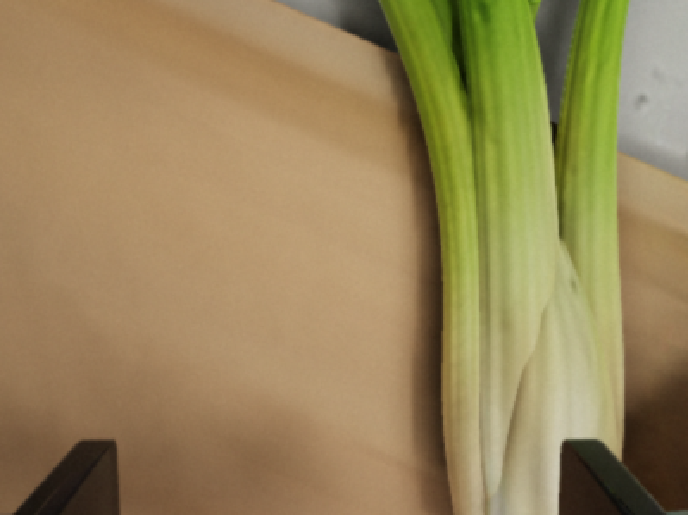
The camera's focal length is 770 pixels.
Between the point at (6, 257) and the green celery at (530, 340), what's the distance?
a. 9.9 cm
b. 37.9 cm
c. 19.4 cm
c.
Let me know the depth of the green celery at (530, 340).
a. 16.1 cm
b. 10.3 cm
c. 25.4 cm
d. 6.5 cm
c.
If I'm looking through this camera, how far away is the point at (400, 415)?
a. 28.6 cm
b. 13.5 cm
c. 60.5 cm
a.
Compute the depth of the point at (269, 400) in camera coordinates.
a. 28.6 cm
b. 60.9 cm
a.
I want to know how far the point at (507, 155) is from the camera.
a. 54.2 cm
b. 111.9 cm
c. 12.7 cm
d. 26.2 cm
d.
